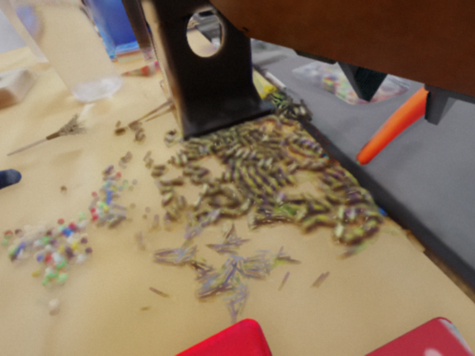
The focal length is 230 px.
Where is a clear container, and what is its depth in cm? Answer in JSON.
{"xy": [79, 53], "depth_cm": 25.2}
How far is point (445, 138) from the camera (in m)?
0.165
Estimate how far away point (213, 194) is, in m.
0.159
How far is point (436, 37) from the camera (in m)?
0.061
